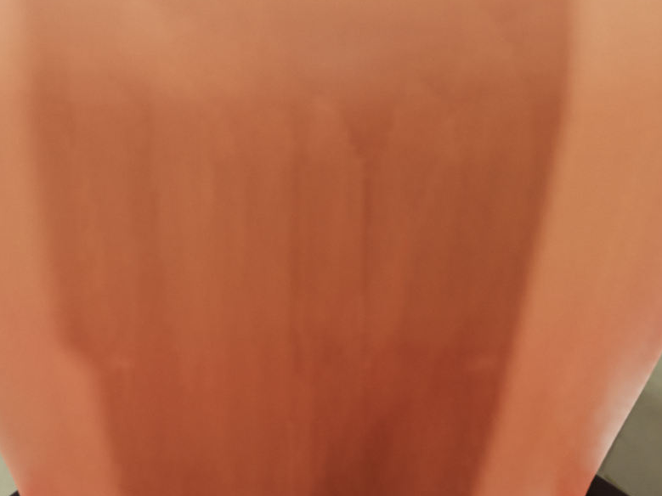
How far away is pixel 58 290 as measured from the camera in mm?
32

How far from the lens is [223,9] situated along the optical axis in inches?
0.96

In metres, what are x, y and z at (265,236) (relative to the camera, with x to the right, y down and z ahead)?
(-0.003, -0.001, 0.028)

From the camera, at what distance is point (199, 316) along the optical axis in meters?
0.03

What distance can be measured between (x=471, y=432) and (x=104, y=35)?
3.0 cm

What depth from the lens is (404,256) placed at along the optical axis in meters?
0.03

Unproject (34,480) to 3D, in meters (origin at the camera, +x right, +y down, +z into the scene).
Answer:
(-0.025, 0.019, 0.046)

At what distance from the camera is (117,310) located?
31mm

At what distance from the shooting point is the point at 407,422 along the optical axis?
0.03m

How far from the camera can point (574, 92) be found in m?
0.03

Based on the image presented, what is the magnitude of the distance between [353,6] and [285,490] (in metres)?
0.03

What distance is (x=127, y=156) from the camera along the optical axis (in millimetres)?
27

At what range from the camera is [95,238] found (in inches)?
1.14

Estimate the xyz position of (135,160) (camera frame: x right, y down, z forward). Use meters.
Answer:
(-0.009, -0.004, 0.027)

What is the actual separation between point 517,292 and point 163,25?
0.89 inches

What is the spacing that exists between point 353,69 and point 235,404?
0.066ft
